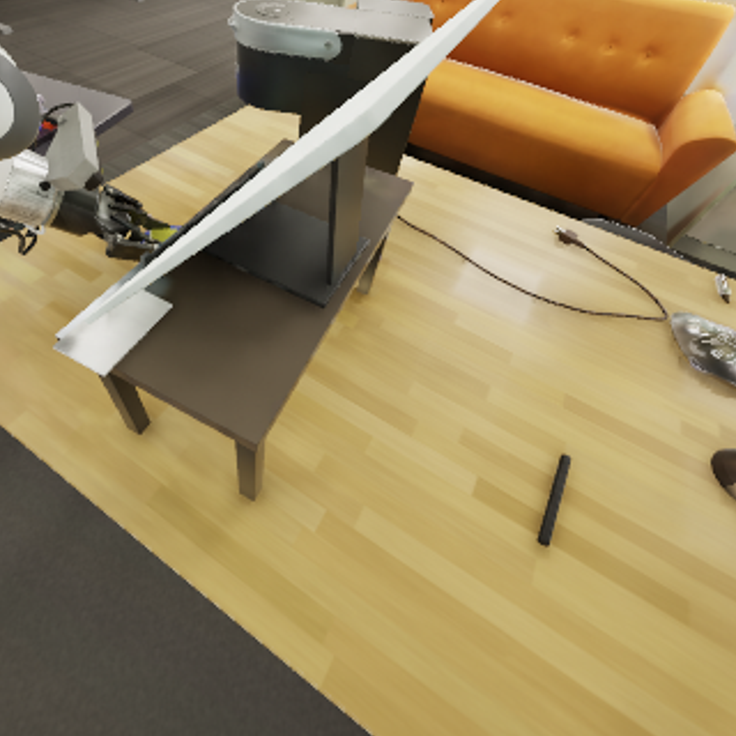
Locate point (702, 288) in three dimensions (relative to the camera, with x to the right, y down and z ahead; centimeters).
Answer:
(58.0, -16.1, 84.9)

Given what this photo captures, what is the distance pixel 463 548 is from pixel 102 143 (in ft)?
7.896

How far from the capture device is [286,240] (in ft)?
1.295

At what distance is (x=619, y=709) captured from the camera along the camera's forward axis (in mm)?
455

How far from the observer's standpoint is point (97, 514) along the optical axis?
1001mm

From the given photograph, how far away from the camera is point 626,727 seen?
449mm

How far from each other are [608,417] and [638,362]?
13.3 cm

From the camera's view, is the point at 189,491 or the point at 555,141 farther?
the point at 555,141

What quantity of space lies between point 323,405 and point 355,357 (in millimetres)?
91

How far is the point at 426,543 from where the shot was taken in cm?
48.1

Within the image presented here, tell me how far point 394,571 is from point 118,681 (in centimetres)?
82.5

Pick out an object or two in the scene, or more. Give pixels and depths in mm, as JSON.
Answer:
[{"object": "white board", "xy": [307, 159], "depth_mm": 118}, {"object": "dark brown stand", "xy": [208, 355], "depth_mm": 313}]

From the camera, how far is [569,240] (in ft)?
2.733

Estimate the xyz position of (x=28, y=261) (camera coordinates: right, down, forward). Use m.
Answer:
(-0.532, -0.168, 0.532)

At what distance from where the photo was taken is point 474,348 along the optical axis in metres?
0.646

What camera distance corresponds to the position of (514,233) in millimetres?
831

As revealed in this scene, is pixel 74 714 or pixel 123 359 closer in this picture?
pixel 123 359

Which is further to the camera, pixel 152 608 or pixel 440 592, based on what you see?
pixel 152 608
